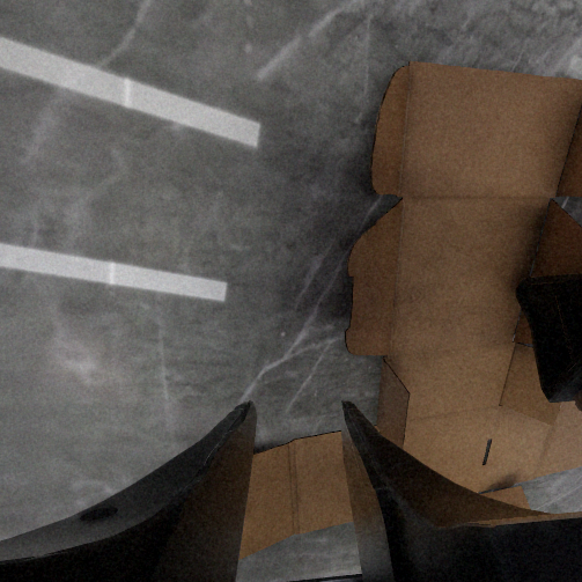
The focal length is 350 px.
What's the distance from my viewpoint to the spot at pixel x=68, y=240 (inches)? about 7.3 inches
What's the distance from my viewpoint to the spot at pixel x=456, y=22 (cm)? about 17.0 centimeters
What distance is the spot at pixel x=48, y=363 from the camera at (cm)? about 20.2 centimeters
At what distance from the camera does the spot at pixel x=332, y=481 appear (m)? about 0.252 meters
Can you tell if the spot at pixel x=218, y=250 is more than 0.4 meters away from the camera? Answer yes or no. no
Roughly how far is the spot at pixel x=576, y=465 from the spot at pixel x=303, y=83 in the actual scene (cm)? about 40.6 centimeters
